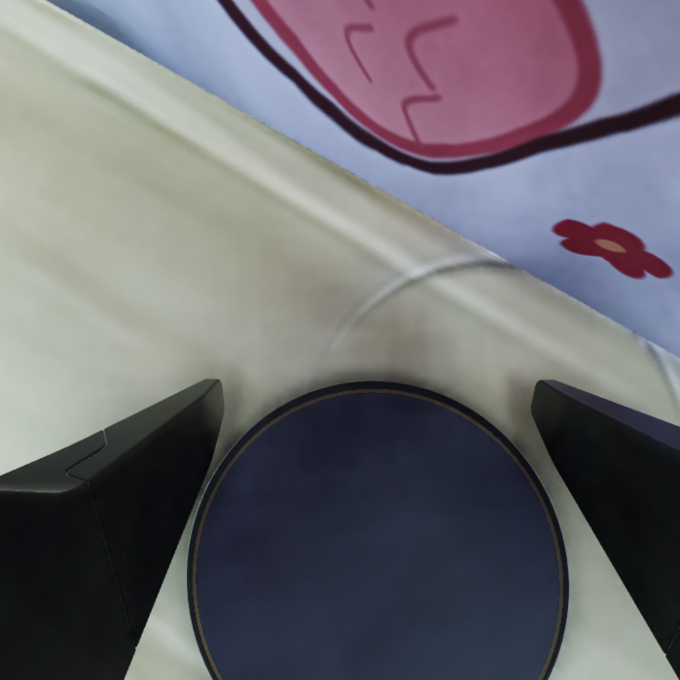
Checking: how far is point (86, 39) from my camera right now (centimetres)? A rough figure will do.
The depth is 14 cm.
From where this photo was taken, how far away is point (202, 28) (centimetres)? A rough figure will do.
12 cm.
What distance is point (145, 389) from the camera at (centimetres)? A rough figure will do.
Looks like 13 cm.
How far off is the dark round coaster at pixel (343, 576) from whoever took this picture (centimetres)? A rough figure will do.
Estimated at 12 cm.
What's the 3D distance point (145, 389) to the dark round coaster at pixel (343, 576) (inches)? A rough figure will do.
I'd say 3 in.
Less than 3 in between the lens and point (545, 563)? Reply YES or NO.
NO
